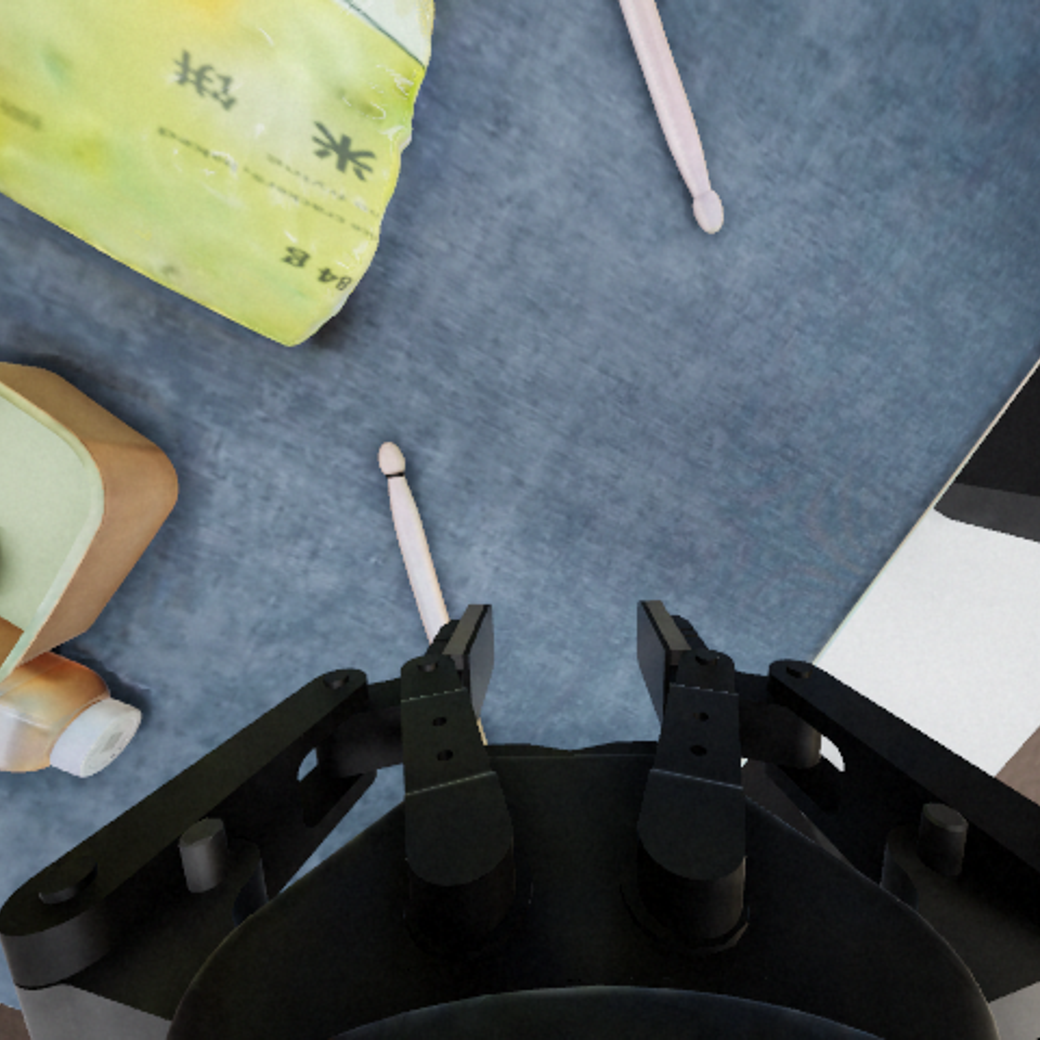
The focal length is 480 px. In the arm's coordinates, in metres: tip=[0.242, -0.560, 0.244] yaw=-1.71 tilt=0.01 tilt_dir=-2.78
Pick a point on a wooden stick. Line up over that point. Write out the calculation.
Wooden stick: pixel (425, 594)
Where the gripper would land: (560, 529)
Offset right in the picture: about -0.081 m
Offset up in the picture: about -0.035 m
Picture right, in the arm's axes = (cos(yaw), sin(yaw)) = (cos(-1.71), sin(-1.71)) = (-0.139, -0.990)
Picture up, in the arm's axes = (-sin(yaw), cos(yaw)) = (0.990, -0.139)
Move = offset right * picture right + offset up * picture up = -0.081 * (-0.139, -0.990) + (-0.035) * (0.990, -0.139) = (-0.023, 0.085) m
New position = tip + move = (0.242, -0.560) + (-0.023, 0.085) = (0.219, -0.475) m
Length of the move = sqrt((-0.023)^2 + 0.085^2) = 0.088 m
Lined up before moving (within 0.02 m)? 0.088 >= 0.02, so no
